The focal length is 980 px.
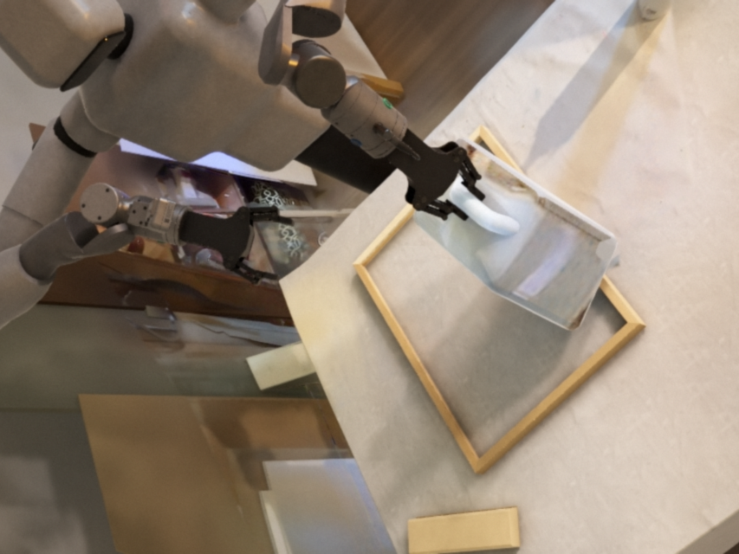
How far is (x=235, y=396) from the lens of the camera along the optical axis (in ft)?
7.567

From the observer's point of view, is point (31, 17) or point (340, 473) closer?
point (31, 17)

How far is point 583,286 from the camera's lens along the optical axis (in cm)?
126.1

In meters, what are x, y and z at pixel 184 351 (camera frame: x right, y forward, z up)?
(-0.445, 2.363, -0.180)

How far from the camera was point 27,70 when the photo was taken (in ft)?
4.349

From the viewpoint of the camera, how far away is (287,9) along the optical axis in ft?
3.321

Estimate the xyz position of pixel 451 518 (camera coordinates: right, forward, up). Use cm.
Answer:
(11.6, 137.9, -33.9)

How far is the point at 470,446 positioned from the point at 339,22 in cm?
65.0

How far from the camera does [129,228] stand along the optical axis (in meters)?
1.376

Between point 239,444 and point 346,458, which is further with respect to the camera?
point 346,458

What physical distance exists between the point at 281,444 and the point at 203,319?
0.454 m

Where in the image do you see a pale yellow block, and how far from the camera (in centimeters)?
[425,533], 140.2 centimeters

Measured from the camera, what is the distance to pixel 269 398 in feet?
7.578

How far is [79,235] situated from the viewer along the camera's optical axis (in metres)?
1.411

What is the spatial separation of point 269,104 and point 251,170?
1.378m

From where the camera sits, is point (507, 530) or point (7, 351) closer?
point (507, 530)

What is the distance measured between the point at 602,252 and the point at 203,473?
3.635 feet

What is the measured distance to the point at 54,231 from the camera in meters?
1.415
